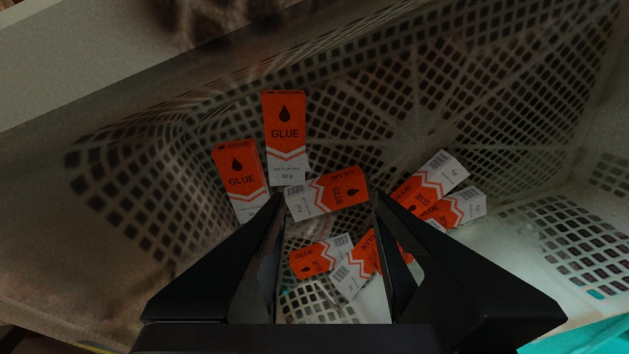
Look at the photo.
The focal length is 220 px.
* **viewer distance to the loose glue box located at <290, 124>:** 19.8 cm.
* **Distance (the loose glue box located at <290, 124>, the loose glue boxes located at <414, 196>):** 17.2 cm.
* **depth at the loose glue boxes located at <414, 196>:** 26.2 cm.
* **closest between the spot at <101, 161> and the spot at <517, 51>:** The spot at <101, 161>.
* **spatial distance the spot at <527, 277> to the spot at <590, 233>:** 10.9 cm.
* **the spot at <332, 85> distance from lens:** 20.7 cm.
